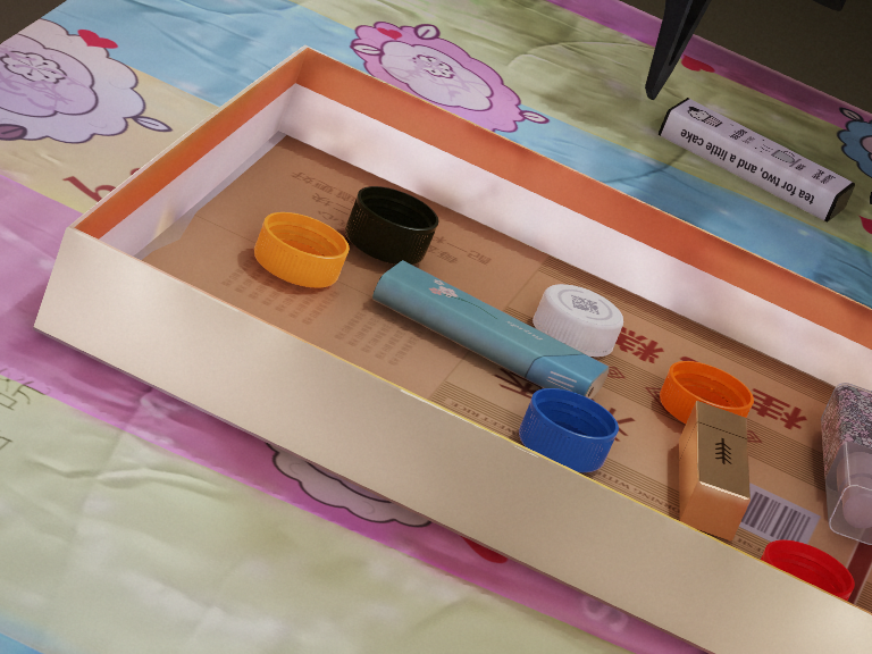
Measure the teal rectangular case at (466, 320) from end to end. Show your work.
True span ≈ 8.3 cm
Opposite edges: (381, 277), (599, 389)
Span in pixels = √((599 − 381)² + (389 − 277)²) = 245 px
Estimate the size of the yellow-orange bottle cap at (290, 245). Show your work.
True span ≈ 3.0 cm
Opposite edges: (259, 233), (342, 266)
Span in pixels = √((342 − 259)² + (266 − 233)²) = 89 px
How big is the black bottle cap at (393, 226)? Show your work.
True span ≈ 3.0 cm
Opposite edges: (350, 211), (431, 240)
Span in pixels = √((431 − 350)² + (240 − 211)²) = 86 px
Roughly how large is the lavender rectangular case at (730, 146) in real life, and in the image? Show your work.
True span ≈ 8.2 cm
Opposite edges: (666, 113), (846, 205)
Span in pixels = √((846 − 666)² + (205 − 113)²) = 202 px
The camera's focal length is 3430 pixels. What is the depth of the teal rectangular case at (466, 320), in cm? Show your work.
Depth = focal length × true span ÷ span in pixels = 3430 × 8.3 ÷ 245 = 116.2 cm
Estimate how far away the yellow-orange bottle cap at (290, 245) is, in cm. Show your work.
Depth = focal length × true span ÷ span in pixels = 3430 × 3.0 ÷ 89 = 115.6 cm
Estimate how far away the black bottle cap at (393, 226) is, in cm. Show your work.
Depth = focal length × true span ÷ span in pixels = 3430 × 3.0 ÷ 86 = 119.7 cm
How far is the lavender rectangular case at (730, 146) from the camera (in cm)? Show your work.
Depth = focal length × true span ÷ span in pixels = 3430 × 8.2 ÷ 202 = 139.2 cm
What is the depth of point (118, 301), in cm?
106.2
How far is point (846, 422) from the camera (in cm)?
117.1
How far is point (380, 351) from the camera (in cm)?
113.9
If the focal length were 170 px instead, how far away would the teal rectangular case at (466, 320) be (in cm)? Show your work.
Depth = focal length × true span ÷ span in pixels = 170 × 8.3 ÷ 245 = 5.8 cm
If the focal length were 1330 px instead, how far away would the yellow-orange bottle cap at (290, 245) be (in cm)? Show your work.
Depth = focal length × true span ÷ span in pixels = 1330 × 3.0 ÷ 89 = 44.8 cm
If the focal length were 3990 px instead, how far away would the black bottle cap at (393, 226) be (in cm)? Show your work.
Depth = focal length × true span ÷ span in pixels = 3990 × 3.0 ÷ 86 = 139.2 cm
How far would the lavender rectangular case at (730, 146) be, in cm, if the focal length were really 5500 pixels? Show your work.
Depth = focal length × true span ÷ span in pixels = 5500 × 8.2 ÷ 202 = 223.3 cm
